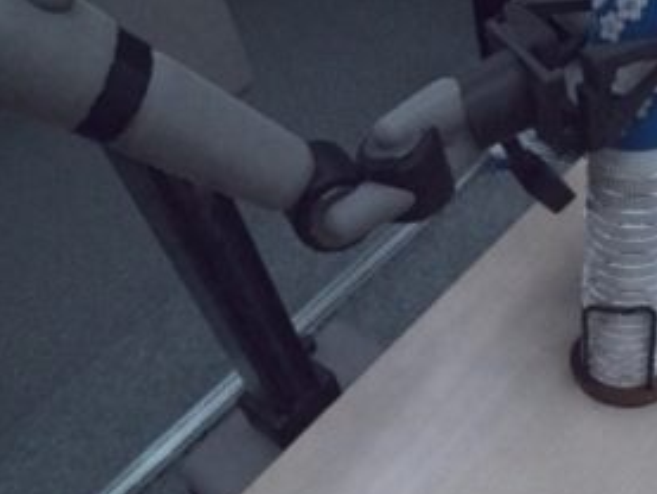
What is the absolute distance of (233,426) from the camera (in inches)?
52.35

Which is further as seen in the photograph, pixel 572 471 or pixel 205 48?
pixel 205 48

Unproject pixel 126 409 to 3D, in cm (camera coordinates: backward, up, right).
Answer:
(-171.8, -41.5, -51.1)

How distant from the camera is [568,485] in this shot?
61.6cm

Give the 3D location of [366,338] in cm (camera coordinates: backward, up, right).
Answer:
(-140.9, -19.3, 8.0)

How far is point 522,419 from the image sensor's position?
0.68 meters

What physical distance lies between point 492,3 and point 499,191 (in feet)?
1.63

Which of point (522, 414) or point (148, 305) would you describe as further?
point (148, 305)

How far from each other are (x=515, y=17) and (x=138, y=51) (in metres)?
0.27

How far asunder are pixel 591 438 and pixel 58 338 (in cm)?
172.1

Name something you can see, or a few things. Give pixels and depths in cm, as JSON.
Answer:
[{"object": "black wire cup holder", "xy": [606, 393], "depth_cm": 66.2}]

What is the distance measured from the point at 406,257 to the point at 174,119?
1.50 meters

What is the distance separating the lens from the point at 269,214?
2173mm

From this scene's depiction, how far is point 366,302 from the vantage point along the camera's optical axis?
1.76 meters

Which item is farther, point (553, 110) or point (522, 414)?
point (522, 414)

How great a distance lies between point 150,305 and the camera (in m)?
2.00

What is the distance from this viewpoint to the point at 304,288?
1870mm

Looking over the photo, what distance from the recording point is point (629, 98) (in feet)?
1.48
